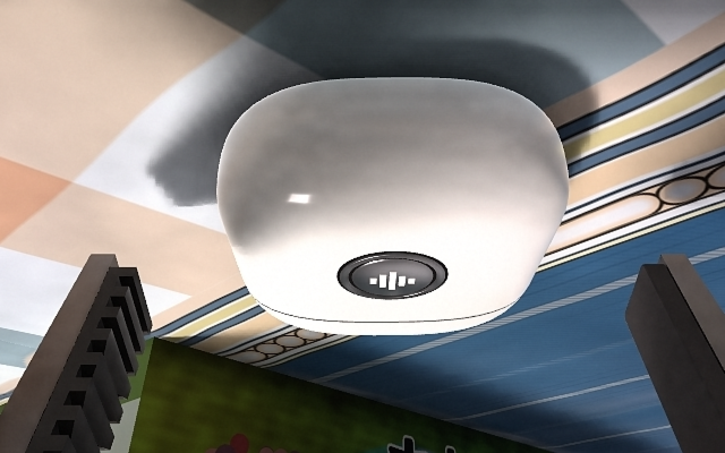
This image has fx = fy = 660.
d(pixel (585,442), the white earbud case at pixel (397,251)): 23.3 cm
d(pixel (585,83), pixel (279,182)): 4.2 cm
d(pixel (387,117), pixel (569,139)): 3.6 cm
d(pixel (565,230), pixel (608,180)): 1.6 cm
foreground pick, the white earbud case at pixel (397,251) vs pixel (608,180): the white earbud case at pixel (397,251)
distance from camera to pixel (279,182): 7.7 cm
